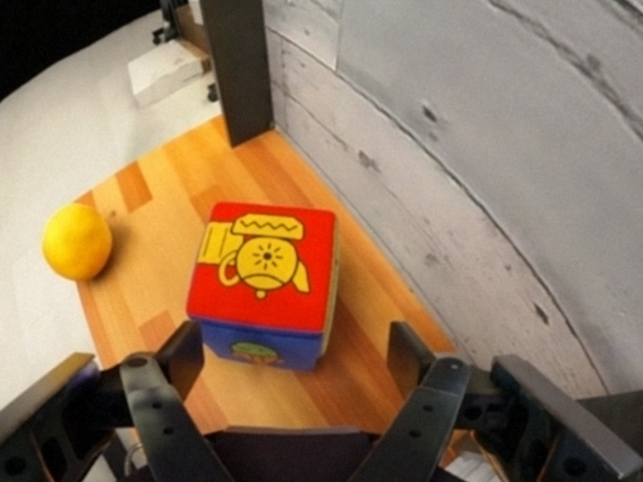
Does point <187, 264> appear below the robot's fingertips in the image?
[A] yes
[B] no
B

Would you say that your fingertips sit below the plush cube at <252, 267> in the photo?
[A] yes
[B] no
A

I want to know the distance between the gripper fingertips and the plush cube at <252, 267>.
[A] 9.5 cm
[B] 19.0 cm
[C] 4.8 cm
C

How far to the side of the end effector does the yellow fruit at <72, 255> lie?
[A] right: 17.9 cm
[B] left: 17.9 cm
B

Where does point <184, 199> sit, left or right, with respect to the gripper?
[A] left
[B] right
A

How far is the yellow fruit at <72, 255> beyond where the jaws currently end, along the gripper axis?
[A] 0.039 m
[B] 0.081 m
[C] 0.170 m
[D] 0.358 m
B

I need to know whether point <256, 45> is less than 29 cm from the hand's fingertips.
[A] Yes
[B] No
A

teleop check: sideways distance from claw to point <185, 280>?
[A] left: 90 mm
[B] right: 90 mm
A

